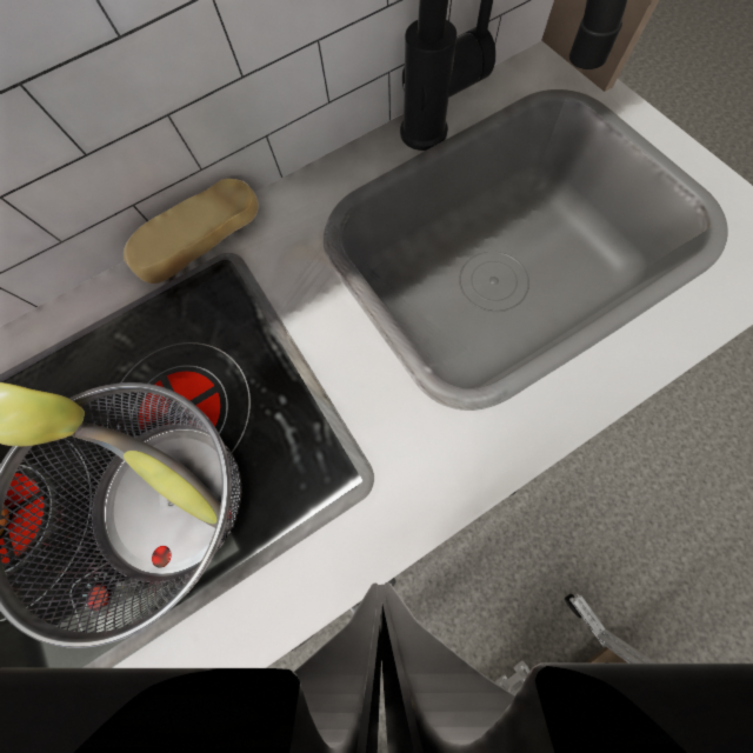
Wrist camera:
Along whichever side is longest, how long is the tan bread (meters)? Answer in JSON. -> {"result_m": 0.095}
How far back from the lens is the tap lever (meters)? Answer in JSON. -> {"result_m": 0.249}
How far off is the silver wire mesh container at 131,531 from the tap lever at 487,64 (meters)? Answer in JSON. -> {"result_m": 0.370}
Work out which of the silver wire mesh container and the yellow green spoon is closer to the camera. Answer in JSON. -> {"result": "yellow green spoon"}
